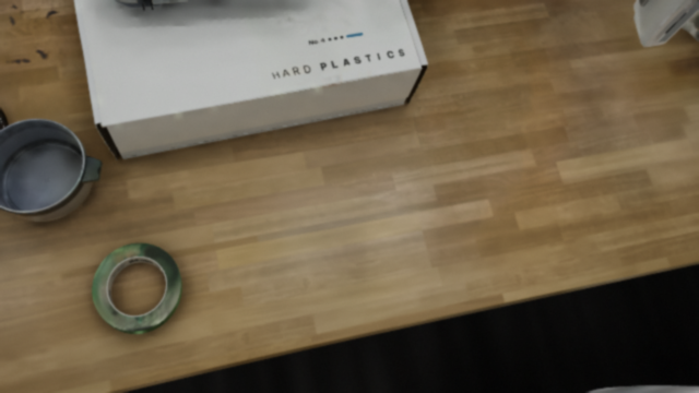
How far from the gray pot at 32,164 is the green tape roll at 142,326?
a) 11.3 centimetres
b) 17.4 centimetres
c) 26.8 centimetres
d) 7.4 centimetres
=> c
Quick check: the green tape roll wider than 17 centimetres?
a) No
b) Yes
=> a
